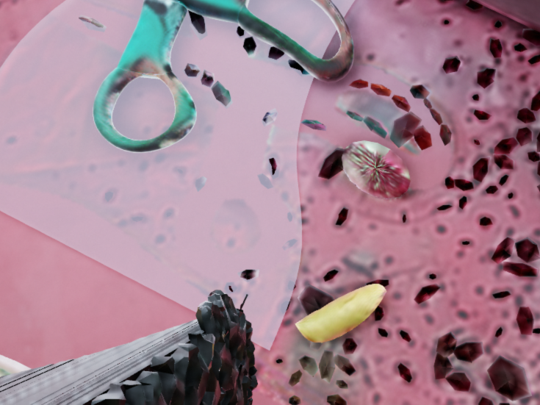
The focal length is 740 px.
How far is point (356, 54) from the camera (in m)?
0.26
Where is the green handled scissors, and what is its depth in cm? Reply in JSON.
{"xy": [167, 11], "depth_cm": 26.2}
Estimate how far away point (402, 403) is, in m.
0.23
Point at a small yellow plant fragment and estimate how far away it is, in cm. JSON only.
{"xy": [350, 317], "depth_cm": 23.4}
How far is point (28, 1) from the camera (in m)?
0.27
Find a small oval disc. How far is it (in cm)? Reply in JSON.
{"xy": [378, 163], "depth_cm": 24.8}
